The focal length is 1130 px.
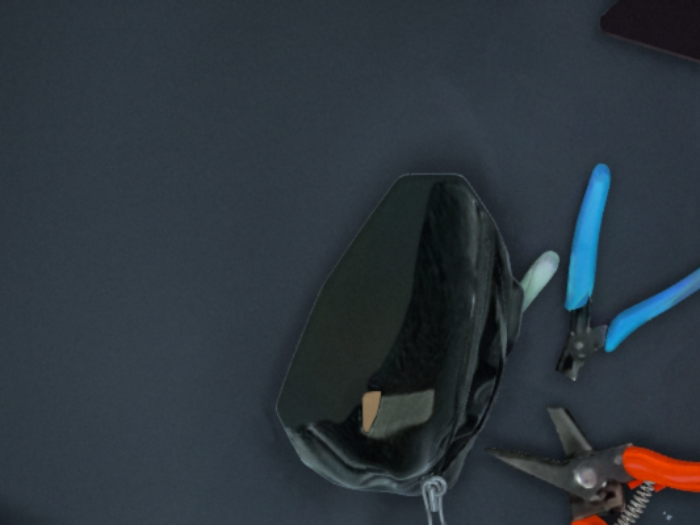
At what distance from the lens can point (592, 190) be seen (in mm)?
625

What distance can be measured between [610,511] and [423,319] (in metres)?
0.15

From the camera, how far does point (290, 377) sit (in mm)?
621

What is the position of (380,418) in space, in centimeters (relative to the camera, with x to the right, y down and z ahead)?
(1.6, 8.1, 58.6)

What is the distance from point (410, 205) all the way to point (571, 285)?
0.10 metres

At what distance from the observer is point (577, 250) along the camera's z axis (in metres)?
0.62

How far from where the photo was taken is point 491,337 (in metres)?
0.60

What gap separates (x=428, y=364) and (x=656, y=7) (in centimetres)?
23.8

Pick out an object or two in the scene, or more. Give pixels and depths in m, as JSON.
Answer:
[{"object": "black pouch", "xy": [402, 381], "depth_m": 0.584}, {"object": "red handled shears", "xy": [603, 490], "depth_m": 0.608}, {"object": "blue handled cutting pliers", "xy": [582, 253], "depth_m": 0.622}]

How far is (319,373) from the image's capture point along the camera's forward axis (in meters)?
0.61

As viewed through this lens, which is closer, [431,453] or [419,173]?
[431,453]

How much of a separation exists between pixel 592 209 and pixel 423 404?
0.15m

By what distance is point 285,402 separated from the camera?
2.042 feet

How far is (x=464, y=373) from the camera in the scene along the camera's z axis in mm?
588

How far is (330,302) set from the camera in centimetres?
62.2

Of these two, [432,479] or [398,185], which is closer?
[432,479]

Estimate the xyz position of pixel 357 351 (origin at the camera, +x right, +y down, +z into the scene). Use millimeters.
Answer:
(4, 47, 600)

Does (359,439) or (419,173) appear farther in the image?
(419,173)
